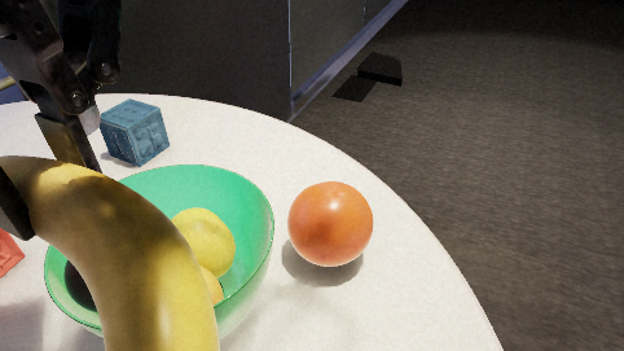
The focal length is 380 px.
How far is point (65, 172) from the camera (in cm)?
15.4
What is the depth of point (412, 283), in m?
0.317
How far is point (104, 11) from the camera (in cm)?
15.3
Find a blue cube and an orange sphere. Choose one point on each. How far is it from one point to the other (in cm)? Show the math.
Blue cube: pixel (135, 139), depth ≈ 44.0 cm
Orange sphere: pixel (329, 215), depth ≈ 28.9 cm
Difference in the image plane ≈ 22.1 cm
Depth difference = 44.0 - 28.9 = 15.1 cm
Distance = √(difference in the image plane² + depth difference²) = √(22.1² + 15.1²) = 26.8 cm
